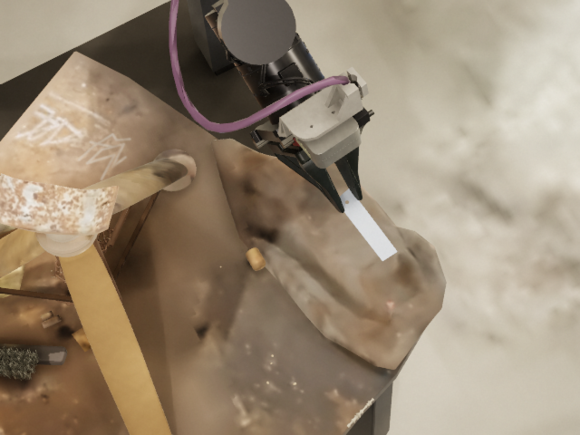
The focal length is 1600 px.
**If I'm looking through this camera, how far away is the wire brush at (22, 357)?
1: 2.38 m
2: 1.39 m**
2

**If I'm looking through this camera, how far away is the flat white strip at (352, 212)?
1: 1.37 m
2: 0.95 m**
1

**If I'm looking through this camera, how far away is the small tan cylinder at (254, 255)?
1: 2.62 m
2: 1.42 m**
2

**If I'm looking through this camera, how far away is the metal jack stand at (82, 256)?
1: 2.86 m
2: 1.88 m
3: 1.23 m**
3

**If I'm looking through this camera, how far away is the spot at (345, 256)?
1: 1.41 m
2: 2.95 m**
1

